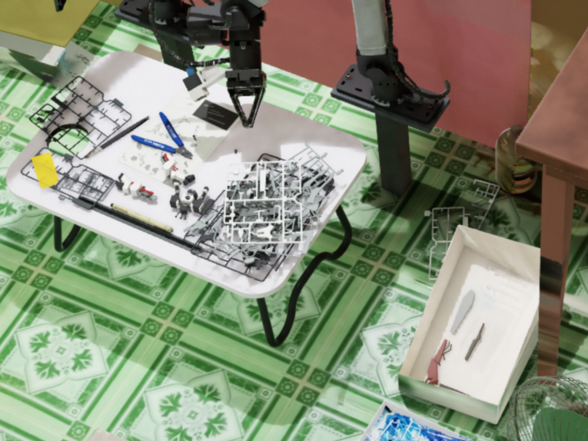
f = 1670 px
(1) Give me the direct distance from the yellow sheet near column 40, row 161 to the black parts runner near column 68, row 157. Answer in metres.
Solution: About 0.05 metres
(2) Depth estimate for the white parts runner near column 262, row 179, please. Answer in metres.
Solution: About 2.99 metres
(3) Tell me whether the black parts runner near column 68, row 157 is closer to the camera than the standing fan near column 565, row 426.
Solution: No
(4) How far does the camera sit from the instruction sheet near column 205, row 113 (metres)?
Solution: About 3.16 metres
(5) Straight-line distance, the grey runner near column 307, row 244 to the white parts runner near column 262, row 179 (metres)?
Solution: About 0.17 metres
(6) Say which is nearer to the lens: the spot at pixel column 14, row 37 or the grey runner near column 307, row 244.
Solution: The grey runner near column 307, row 244
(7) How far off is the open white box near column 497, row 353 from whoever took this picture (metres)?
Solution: About 3.05 metres
